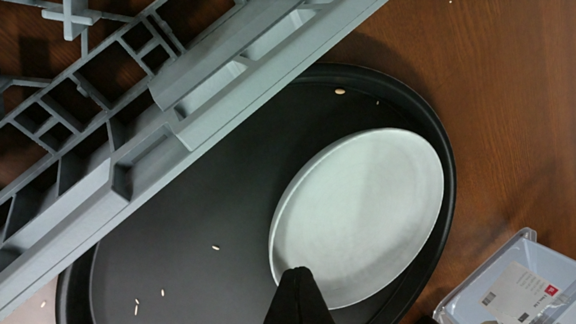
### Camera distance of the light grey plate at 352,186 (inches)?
12.0 in

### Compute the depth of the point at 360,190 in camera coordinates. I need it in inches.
12.3 in

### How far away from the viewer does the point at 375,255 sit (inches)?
14.2 in

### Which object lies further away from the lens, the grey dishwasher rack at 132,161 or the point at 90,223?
the grey dishwasher rack at 132,161

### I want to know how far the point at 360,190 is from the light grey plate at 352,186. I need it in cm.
1.2 cm

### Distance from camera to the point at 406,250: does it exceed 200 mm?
yes

